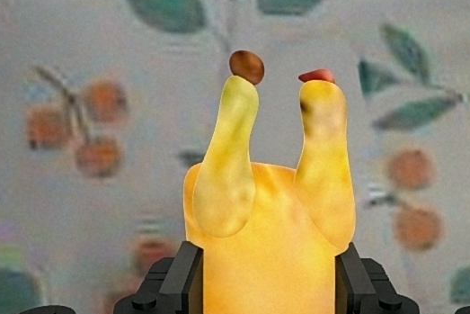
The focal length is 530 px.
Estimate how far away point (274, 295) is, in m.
0.14
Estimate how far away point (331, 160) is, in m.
0.14
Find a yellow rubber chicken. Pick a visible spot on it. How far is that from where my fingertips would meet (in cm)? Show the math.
Where the fingertips would meet: pixel (268, 281), depth ~ 15.1 cm
Yellow rubber chicken: pixel (253, 298), depth ~ 13.6 cm
Forward = object depth - fingertip depth = 13.6 - 15.1 = -1.5 cm
Right of the fingertips ~ -0.3 cm
Down from the fingertips ~ 0.2 cm
Straight-line distance = sqrt(forward**2 + right**2 + down**2) = sqrt((-1.5)**2 + (-0.3)**2 + 0.2**2) = 1.5 cm
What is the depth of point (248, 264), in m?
0.14
